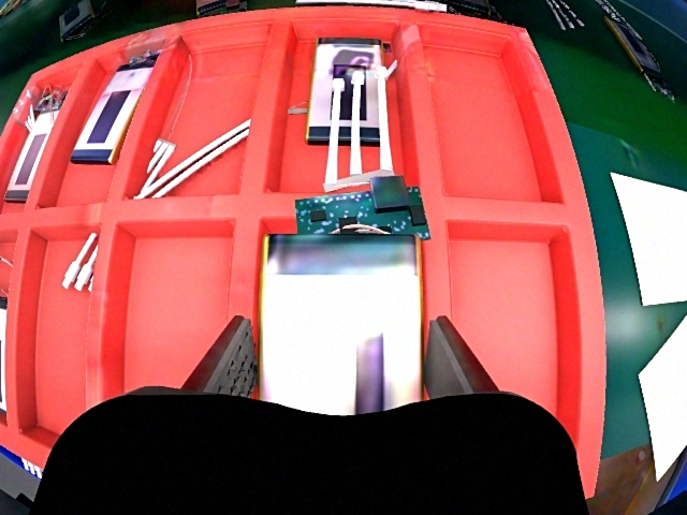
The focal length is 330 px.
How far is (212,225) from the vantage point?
192mm

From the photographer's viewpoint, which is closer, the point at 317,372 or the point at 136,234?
the point at 317,372

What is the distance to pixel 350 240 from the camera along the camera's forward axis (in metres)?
0.12

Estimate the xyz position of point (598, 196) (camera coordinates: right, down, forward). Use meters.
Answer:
(0.212, -0.050, 0.218)

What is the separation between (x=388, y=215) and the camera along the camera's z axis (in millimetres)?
132

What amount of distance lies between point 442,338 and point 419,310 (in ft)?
0.06

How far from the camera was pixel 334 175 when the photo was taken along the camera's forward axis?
142 mm

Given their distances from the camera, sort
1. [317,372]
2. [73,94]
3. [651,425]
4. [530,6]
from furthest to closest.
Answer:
[530,6], [73,94], [651,425], [317,372]

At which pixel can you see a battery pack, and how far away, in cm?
[324, 311], 11.0 cm

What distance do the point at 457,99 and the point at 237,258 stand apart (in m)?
0.20

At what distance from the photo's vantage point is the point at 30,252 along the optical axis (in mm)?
185

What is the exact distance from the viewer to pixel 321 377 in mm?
105

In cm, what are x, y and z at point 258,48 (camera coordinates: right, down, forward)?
(-7.5, -18.4, 24.8)

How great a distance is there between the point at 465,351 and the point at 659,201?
1.028 ft

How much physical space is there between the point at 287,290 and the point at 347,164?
0.429 feet

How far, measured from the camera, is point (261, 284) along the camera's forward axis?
0.11 meters

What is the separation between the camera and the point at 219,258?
202 mm

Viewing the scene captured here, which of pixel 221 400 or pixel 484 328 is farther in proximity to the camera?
pixel 484 328
